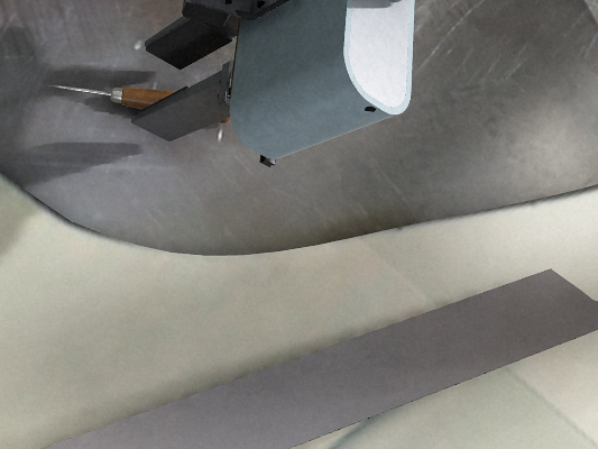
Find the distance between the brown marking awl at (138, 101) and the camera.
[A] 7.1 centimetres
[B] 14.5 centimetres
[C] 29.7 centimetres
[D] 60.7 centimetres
D
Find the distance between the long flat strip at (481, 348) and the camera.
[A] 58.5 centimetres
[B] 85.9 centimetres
A
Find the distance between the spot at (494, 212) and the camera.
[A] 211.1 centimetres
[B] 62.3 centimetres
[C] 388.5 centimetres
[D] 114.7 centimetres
B
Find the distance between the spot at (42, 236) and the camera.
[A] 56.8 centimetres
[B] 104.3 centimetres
A
